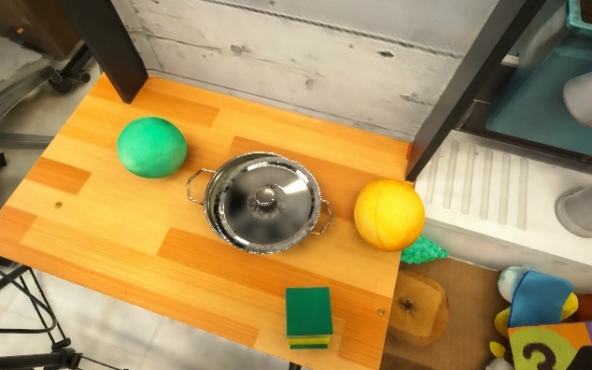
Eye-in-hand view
**The steel lid at 260,204 — depth?**
28.0cm

**Determine the distance from the steel lid at 260,204 to the surface at 581,138.**
28.5cm

**Could you estimate how far the yellow ball at 387,208 is from the camera?**
26.6cm

**Estimate the extra distance from the camera to the black stand at 49,361 compared with the surface at 460,309.**
26.3cm

